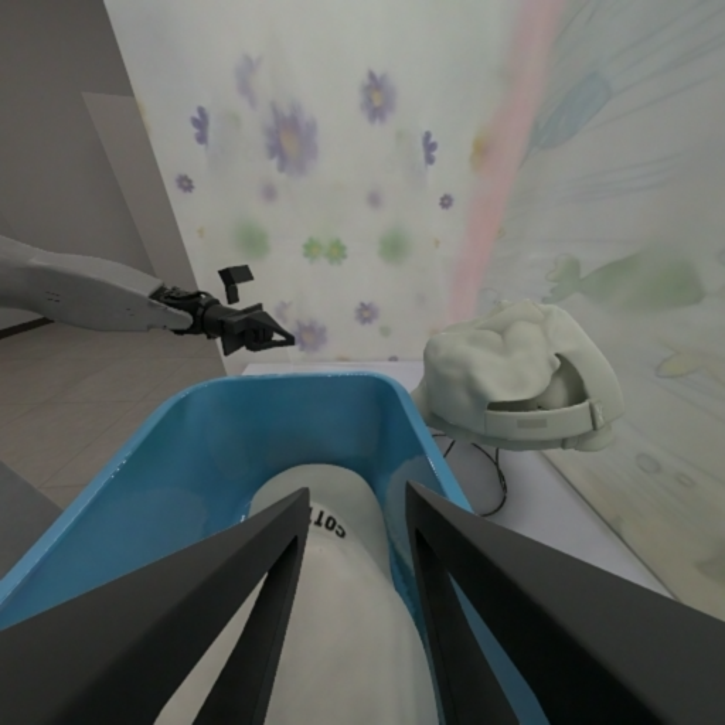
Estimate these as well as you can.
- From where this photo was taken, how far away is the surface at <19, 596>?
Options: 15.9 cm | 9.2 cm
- 9.2 cm
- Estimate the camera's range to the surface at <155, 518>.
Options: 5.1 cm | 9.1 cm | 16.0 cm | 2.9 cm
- 16.0 cm
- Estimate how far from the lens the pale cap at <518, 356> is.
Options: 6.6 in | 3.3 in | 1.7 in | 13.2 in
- 6.6 in
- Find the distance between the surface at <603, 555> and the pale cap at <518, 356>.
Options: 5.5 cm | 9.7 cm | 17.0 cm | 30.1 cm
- 30.1 cm
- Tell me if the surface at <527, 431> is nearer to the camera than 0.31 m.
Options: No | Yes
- Yes
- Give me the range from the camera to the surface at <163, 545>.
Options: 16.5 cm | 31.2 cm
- 16.5 cm
